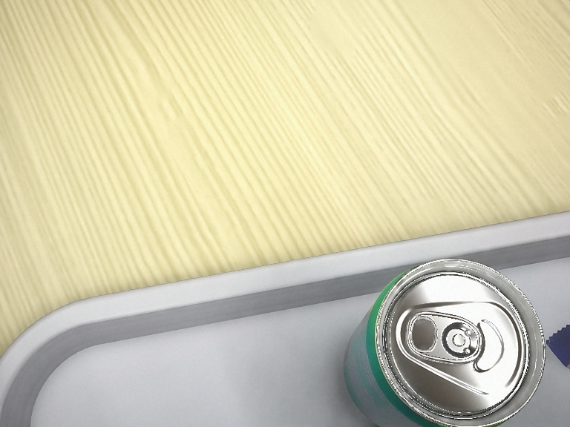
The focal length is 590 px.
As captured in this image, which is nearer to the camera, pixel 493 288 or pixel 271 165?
pixel 493 288

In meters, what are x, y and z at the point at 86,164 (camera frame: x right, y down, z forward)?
(-0.112, -0.028, 0.330)

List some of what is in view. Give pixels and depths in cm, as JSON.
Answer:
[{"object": "green soda can", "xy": [427, 356], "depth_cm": 18.6}]

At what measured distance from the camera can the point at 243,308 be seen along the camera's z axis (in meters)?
0.291

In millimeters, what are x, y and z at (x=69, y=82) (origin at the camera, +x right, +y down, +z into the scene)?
(-128, -78, 348)

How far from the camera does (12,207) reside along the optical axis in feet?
1.052

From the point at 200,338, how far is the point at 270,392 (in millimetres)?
43

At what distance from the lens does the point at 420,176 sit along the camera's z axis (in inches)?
12.87

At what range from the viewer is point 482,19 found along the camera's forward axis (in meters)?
0.364

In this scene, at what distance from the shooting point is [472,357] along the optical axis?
18.6 centimetres

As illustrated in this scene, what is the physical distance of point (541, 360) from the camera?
7.29 inches

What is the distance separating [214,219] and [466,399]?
0.569 ft

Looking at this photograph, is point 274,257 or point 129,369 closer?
point 129,369

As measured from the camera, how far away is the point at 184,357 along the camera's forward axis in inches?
11.33

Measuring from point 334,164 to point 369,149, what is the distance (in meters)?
0.023

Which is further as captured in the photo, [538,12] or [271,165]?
[538,12]

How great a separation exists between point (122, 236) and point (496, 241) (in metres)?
0.194

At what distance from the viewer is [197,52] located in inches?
13.99
